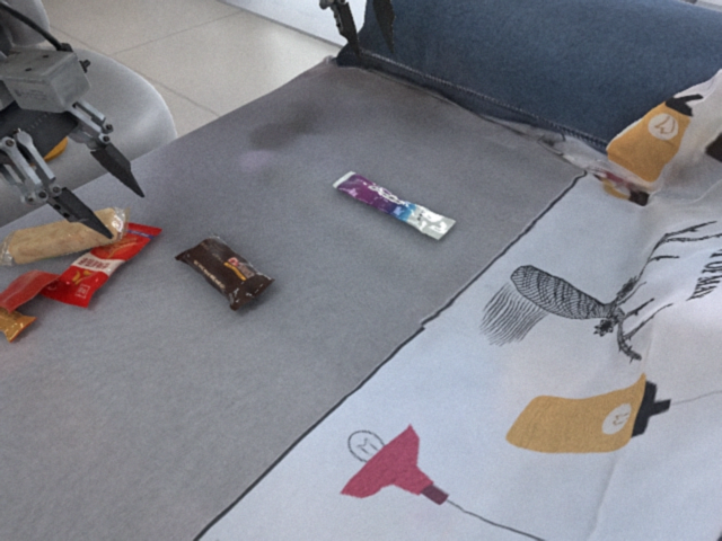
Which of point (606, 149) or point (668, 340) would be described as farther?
point (606, 149)

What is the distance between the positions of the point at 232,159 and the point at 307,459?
1.444 ft

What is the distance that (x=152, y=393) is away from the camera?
1.427 feet

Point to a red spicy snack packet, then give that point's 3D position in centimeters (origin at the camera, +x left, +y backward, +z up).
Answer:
[82, 286], at (28.8, -50.6, -1.7)

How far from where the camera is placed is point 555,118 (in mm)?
675

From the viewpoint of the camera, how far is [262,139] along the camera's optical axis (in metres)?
0.715

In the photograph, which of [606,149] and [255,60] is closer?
[606,149]

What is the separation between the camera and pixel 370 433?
408mm

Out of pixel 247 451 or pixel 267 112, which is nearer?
pixel 247 451

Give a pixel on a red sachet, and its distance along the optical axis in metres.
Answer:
(21, 290), 0.490 metres

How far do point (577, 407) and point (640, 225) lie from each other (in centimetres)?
28.8

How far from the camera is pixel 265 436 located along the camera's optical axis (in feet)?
1.341

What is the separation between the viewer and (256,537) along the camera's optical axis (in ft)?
1.161

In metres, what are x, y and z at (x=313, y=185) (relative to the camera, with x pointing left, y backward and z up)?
(0.063, -0.648, 0.113)

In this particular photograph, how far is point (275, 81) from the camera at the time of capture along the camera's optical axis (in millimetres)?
1574

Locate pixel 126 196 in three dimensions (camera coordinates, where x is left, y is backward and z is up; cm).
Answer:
(29.8, -62.3, 9.4)

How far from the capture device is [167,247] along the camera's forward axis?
561mm

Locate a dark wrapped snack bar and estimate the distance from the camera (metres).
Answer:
[212, 263], 0.524 metres

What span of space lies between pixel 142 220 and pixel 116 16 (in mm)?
1757

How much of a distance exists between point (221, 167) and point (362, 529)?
494 millimetres
